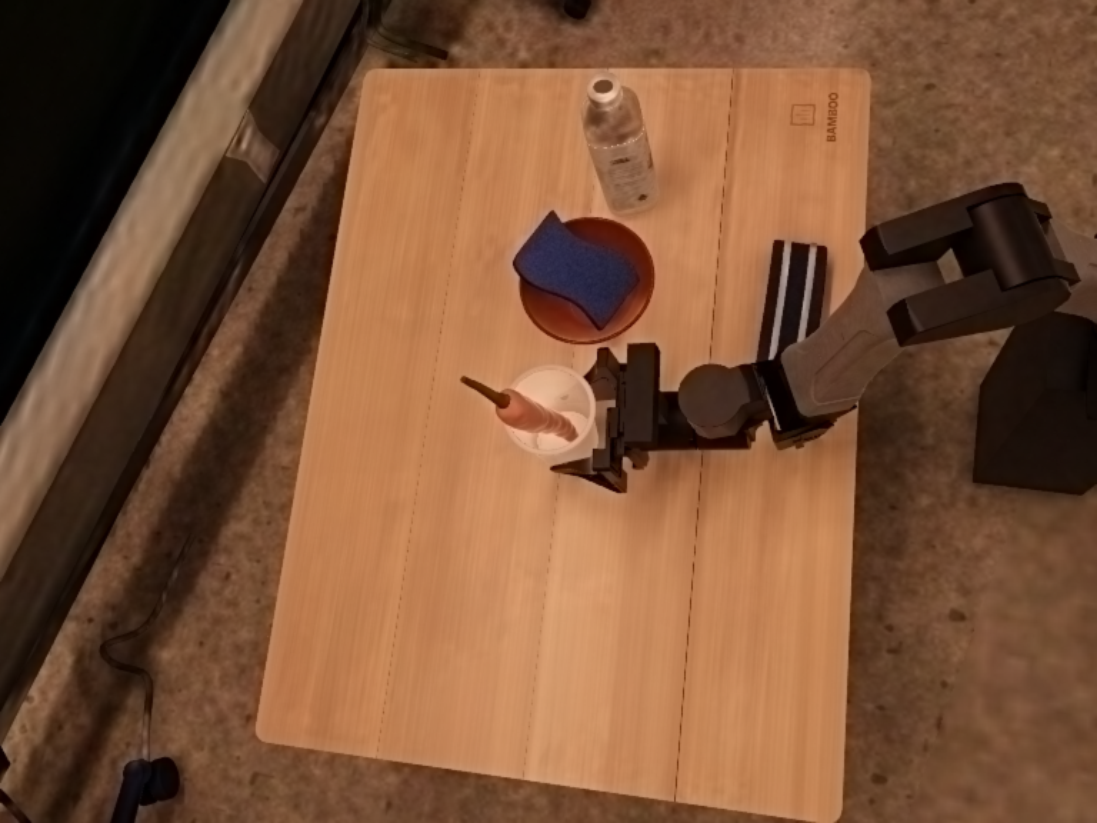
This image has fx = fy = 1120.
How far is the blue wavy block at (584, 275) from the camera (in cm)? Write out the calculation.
Physical span ≈ 12.0 cm
Endpoints: (528, 238), (623, 301)
Span in the image = √((623 − 528)² + (301 − 238)²) = 114 px
Depth = focal length × physical span / span in the image = 1120 × 12.0 / 114 = 117.9 cm
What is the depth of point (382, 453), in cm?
122.8
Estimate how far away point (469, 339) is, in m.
1.25
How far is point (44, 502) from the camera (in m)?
1.34
